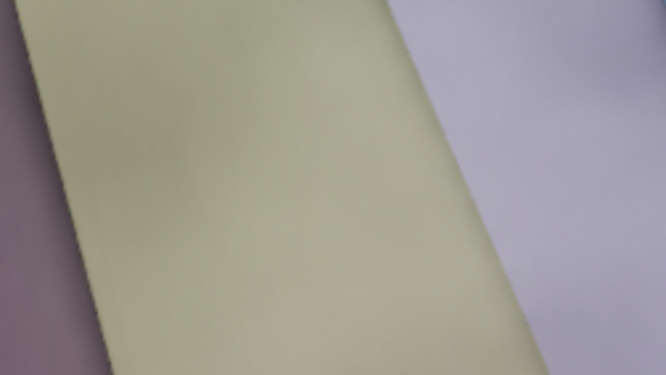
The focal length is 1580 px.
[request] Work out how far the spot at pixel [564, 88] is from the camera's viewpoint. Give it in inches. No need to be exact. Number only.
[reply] 21
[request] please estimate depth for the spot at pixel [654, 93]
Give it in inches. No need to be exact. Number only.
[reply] 20
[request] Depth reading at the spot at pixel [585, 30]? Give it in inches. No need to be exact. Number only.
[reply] 21
